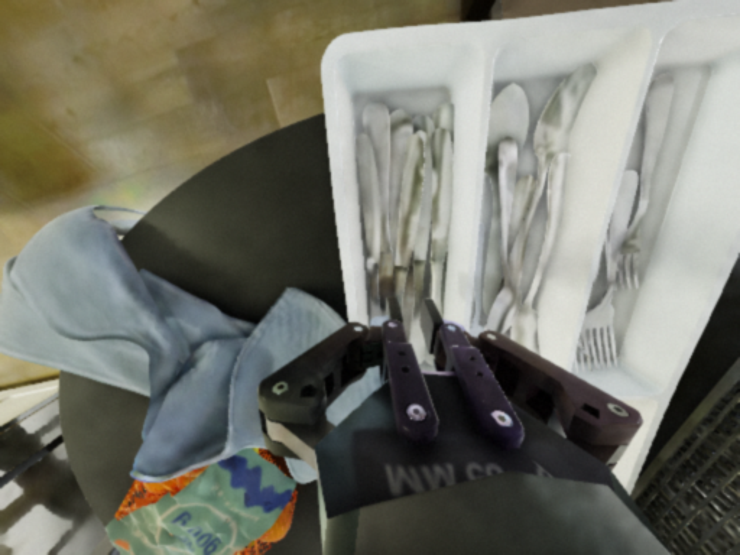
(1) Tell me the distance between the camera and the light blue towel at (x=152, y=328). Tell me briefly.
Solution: The depth is 20 cm.
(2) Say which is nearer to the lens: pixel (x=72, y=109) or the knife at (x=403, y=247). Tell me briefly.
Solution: The knife at (x=403, y=247) sits closer.
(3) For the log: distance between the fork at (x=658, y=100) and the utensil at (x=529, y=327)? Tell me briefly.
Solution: I'd say 20 cm.
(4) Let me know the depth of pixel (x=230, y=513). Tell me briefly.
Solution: Looks like 26 cm.
